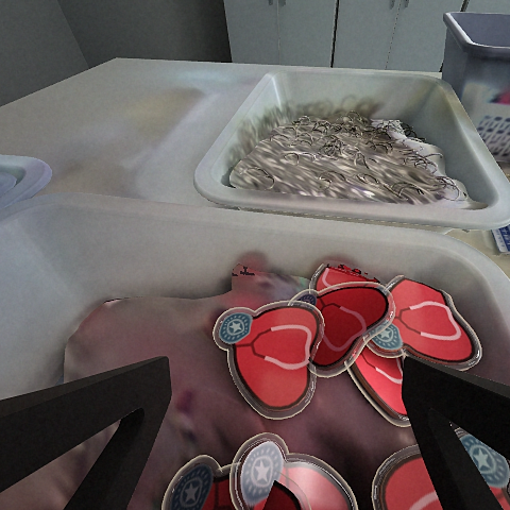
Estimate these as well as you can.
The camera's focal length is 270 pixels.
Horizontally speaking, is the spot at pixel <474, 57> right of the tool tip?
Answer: Yes.
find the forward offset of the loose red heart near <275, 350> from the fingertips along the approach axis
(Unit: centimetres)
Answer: That'd be 4.5 centimetres.
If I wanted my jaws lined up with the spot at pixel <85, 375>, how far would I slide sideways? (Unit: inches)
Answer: About 4.9 inches left.
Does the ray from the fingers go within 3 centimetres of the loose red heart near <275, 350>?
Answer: Yes.
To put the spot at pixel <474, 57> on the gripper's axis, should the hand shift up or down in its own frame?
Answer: Go up.
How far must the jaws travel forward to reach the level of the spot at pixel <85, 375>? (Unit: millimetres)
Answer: Estimated 73 millimetres.
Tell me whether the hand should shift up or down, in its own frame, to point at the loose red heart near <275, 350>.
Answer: You'd move down.
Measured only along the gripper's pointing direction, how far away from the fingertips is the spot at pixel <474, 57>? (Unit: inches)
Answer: Looks like 10.4 inches.
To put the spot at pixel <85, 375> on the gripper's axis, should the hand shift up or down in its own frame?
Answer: You'd move down.
